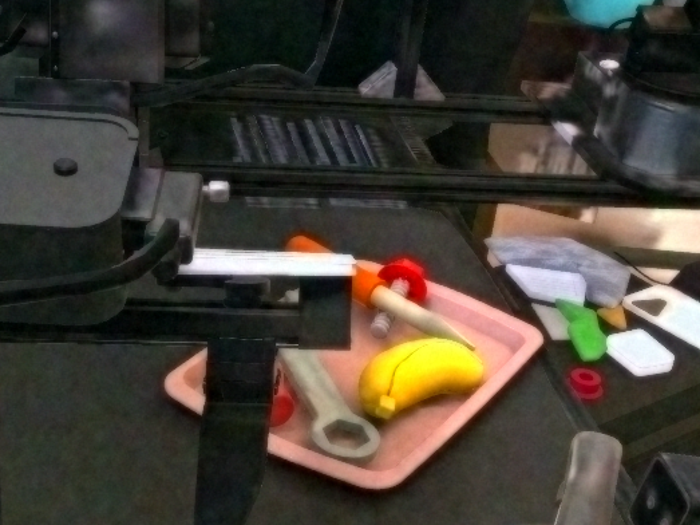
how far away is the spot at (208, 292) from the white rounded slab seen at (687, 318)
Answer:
About 560 mm, straight-line.
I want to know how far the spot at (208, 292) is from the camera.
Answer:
813 mm, roughly.
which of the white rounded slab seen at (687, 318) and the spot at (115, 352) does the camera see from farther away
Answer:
The white rounded slab seen at (687, 318) lies farther out.
